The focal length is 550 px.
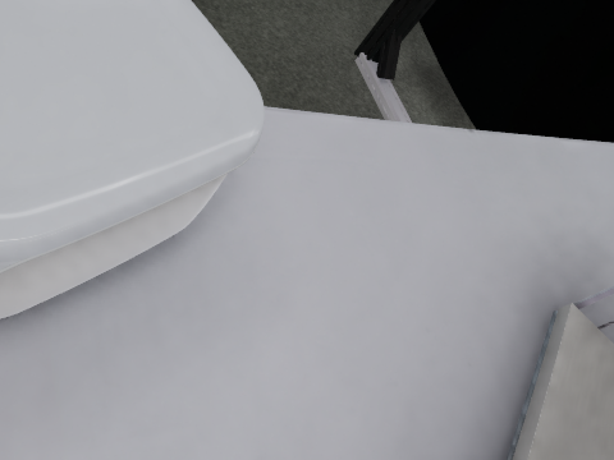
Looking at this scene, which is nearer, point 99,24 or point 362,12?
point 99,24

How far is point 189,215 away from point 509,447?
0.585 feet

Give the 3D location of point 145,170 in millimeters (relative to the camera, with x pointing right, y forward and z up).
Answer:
(-46, 153, 17)

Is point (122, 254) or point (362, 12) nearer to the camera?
point (122, 254)

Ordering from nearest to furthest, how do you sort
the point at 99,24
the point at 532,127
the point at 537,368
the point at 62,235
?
the point at 62,235 < the point at 99,24 < the point at 537,368 < the point at 532,127

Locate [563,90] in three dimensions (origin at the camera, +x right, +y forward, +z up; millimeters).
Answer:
(568, 1260, 312)

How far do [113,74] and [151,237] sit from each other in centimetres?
5.7

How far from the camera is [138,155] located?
0.156 meters

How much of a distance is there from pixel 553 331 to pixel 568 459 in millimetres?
75

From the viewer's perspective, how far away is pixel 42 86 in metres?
0.151

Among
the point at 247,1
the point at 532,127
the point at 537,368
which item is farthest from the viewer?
the point at 247,1

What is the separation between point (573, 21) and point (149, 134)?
1327 millimetres

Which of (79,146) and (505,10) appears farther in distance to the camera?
(505,10)

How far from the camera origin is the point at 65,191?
137 mm

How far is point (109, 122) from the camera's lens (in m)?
0.157

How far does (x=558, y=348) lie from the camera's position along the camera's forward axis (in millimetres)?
288

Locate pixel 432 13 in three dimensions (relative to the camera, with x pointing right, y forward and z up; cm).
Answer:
(35.3, 157.3, 61.2)

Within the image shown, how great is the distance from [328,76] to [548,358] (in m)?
1.279

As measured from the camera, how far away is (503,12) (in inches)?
53.89

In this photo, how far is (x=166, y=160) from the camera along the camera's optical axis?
0.159m

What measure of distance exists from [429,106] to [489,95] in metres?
0.258

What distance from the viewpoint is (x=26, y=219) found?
0.419 ft

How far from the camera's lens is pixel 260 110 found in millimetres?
189
